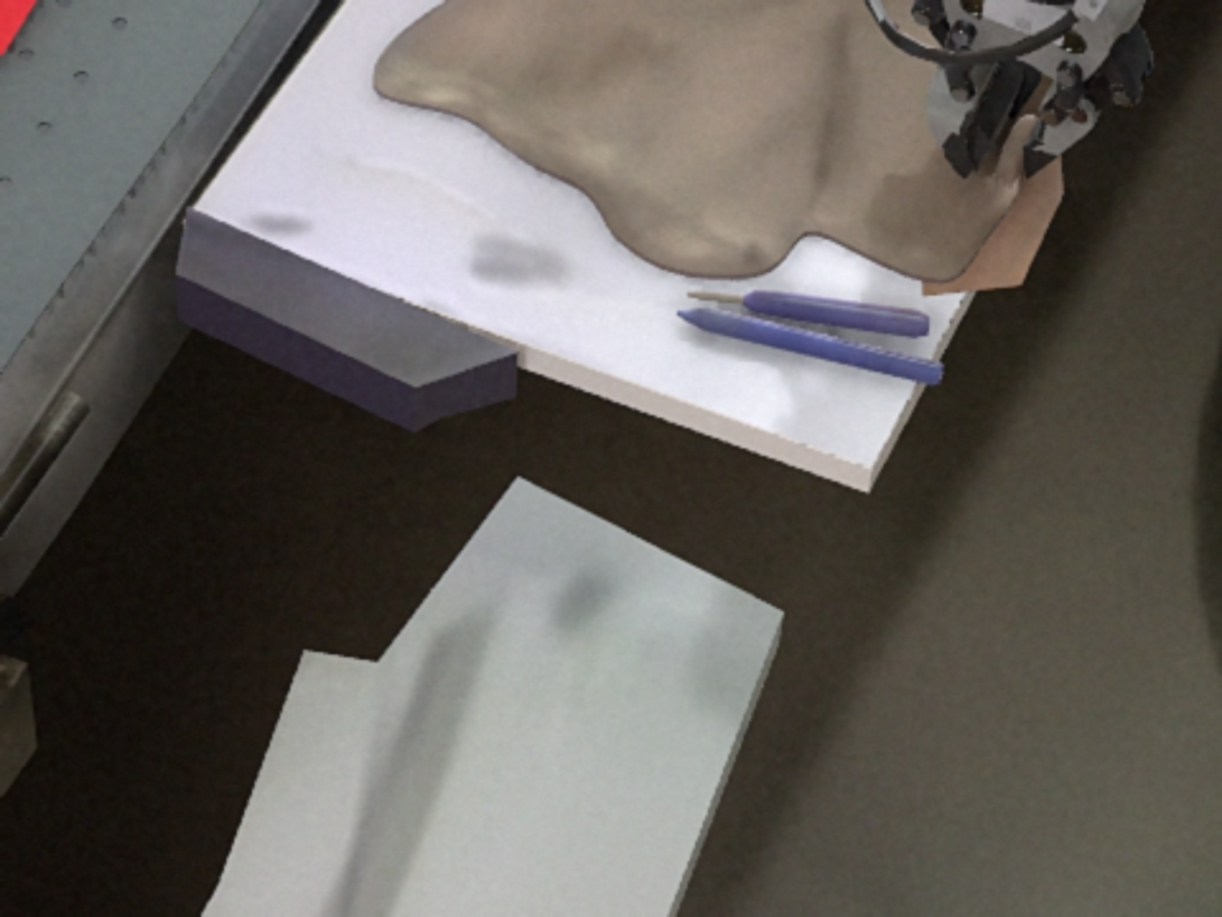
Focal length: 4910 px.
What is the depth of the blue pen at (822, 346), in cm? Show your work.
Physical size ≈ 10.5 cm
Edge pixels: (677, 312), (941, 374)
Size in pixels = √((941 − 677)² + (374 − 312)²) = 271 px
Distance = focal length × physical size ÷ size in pixels = 4910 × 10.5 ÷ 271 = 190.2 cm
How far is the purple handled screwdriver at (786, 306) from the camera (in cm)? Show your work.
Physical size ≈ 9.5 cm
Edge pixels: (687, 293), (929, 325)
Size in pixels = √((929 − 687)² + (325 − 293)²) = 244 px
Distance = focal length × physical size ÷ size in pixels = 4910 × 9.5 ÷ 244 = 191.2 cm
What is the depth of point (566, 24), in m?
1.977
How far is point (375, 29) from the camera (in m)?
1.974
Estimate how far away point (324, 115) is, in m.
1.947
